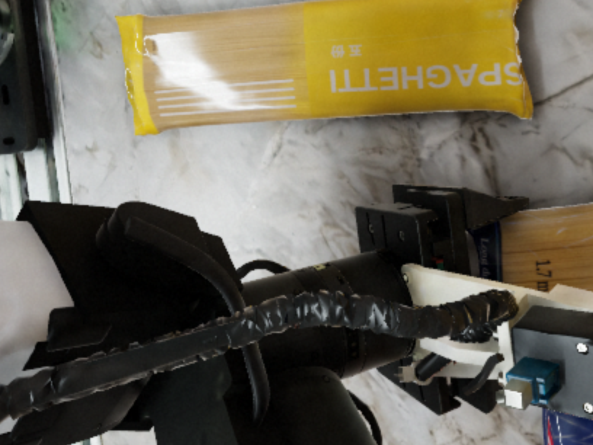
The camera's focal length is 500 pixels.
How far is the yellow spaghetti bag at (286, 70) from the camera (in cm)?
33.1
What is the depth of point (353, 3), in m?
0.320
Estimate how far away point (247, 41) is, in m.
0.335
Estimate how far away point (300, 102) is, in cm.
33.4
